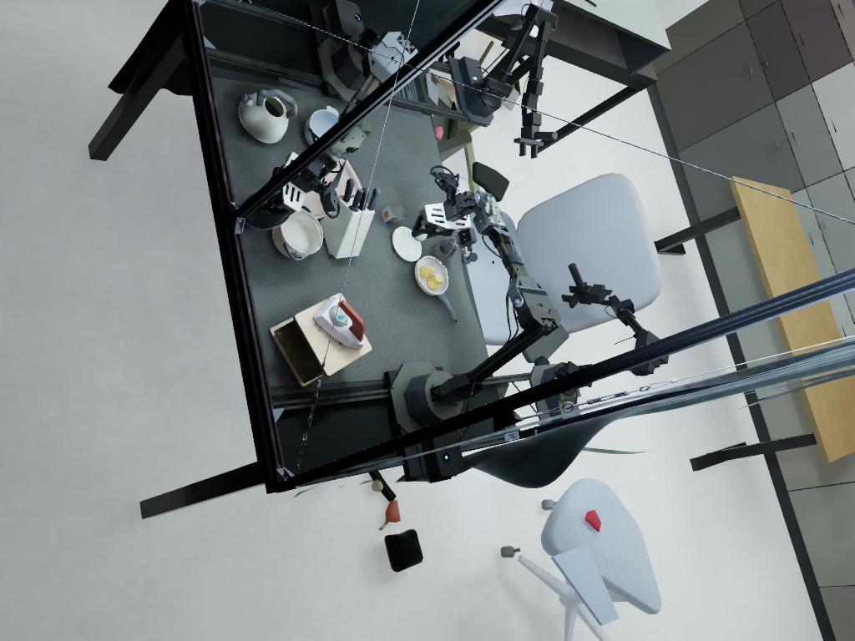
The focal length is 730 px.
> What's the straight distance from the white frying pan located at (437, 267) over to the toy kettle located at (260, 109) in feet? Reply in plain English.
It's about 2.1 ft.
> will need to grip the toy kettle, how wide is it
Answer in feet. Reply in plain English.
Maybe 0.4 ft.
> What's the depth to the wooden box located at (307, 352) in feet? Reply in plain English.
5.2 ft, roughly.
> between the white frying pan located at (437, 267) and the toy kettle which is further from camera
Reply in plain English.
The more distant is the white frying pan.
